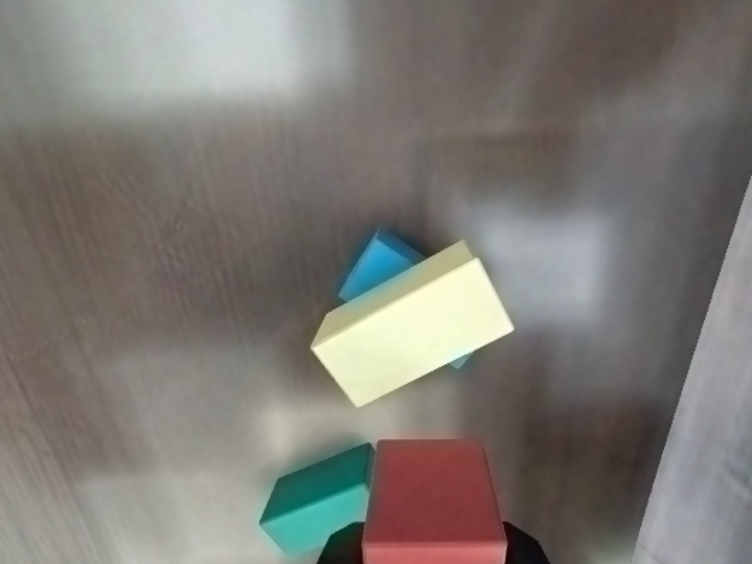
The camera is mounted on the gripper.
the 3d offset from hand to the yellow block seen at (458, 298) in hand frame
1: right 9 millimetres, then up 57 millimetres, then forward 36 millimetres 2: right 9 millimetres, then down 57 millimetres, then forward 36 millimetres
1: right 9 millimetres, then up 57 millimetres, then forward 36 millimetres
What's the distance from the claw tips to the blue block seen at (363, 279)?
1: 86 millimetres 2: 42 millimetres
1: 86 millimetres
